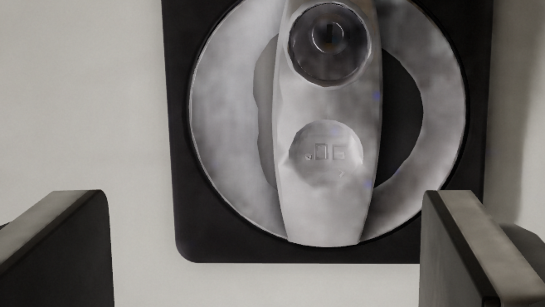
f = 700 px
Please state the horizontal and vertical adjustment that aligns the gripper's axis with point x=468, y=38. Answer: right by 4.6cm, up by 2.3cm
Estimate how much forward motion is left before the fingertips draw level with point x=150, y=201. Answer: about 9.7cm
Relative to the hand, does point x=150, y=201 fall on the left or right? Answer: left
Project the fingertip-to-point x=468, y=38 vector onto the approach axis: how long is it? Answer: about 9.2cm
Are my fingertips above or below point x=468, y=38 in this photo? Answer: below
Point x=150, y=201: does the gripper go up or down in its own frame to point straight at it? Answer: down
